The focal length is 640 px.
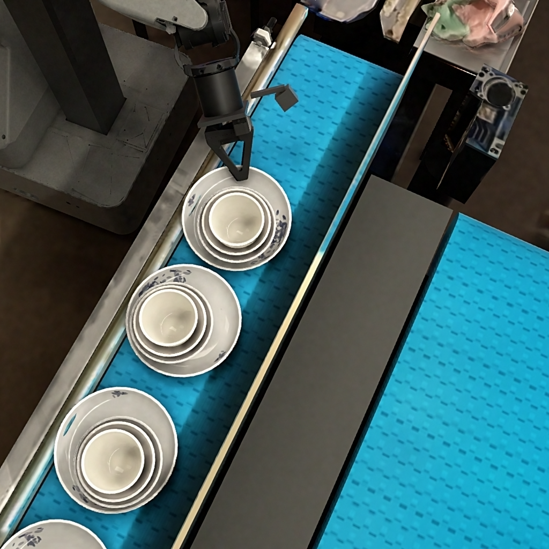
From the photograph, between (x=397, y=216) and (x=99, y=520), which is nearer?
(x=99, y=520)

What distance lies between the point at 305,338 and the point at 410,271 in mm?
191

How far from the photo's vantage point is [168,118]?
1.717m

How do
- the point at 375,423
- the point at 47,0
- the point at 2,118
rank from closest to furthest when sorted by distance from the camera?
the point at 375,423
the point at 47,0
the point at 2,118

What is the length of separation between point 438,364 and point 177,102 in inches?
44.15

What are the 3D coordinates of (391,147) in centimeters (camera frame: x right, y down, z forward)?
(22.8, -24.8, 125.5)

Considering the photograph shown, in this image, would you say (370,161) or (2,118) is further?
(2,118)

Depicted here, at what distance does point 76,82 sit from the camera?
1.473 meters

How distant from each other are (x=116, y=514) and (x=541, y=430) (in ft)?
1.929

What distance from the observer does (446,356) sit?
93.0 centimetres

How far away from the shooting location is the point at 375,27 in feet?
3.841

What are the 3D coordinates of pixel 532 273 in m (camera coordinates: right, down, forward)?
(0.389, -0.002, 0.971)

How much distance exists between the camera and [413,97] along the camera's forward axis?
50.78 inches

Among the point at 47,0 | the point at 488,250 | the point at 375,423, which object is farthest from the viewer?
the point at 47,0

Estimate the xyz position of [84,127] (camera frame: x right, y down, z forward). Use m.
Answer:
(-0.501, -0.388, 1.697)

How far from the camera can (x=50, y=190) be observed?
166.6 cm

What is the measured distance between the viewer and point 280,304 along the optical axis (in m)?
0.909

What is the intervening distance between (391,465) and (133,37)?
1398 millimetres

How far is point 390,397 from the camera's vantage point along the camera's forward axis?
911 mm

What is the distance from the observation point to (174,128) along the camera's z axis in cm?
179.4

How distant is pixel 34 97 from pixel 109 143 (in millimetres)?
210

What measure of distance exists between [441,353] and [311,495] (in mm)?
273

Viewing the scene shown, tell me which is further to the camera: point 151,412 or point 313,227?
point 313,227
